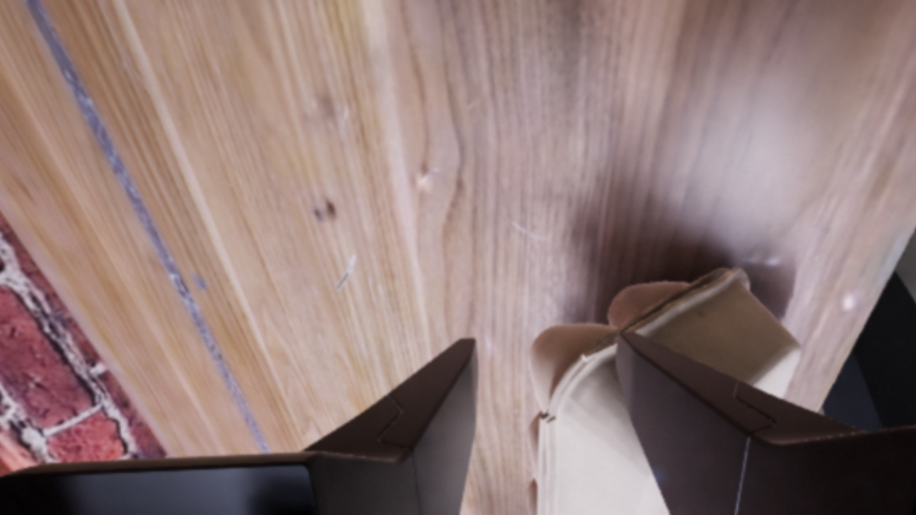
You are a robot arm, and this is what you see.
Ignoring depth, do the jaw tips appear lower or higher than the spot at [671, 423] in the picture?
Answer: higher
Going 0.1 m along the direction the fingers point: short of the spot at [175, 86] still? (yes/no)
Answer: yes
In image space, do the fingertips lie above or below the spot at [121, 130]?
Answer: below
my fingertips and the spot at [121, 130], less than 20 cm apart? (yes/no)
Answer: no
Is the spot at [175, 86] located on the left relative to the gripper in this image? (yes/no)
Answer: yes
